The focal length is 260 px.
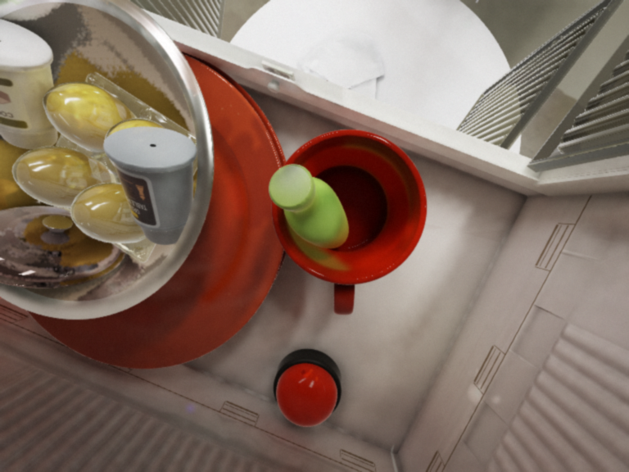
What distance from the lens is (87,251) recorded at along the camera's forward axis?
190mm

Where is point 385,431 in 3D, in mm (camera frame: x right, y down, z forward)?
(71, 195, 257)

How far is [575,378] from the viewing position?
0.141 m

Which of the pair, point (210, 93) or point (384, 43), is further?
point (384, 43)

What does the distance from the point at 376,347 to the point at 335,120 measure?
0.698 ft

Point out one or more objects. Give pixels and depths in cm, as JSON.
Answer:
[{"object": "toy red buzzer", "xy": [317, 390], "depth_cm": 21.9}, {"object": "grey container", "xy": [164, 196], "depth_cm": 14.9}]

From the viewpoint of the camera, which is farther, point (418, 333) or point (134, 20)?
point (418, 333)

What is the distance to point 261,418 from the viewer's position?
0.240 m

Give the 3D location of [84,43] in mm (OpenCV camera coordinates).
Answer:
(-157, -131, 176)

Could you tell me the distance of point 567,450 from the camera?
13.2 cm

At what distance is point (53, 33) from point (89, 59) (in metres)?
0.020

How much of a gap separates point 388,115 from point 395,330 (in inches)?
7.35

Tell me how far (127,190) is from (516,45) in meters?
1.911

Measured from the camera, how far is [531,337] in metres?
0.173

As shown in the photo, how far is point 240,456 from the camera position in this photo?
0.206 meters

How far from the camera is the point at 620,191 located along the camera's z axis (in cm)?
14.8

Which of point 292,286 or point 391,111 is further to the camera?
point 292,286

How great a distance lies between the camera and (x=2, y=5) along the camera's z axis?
0.493 ft
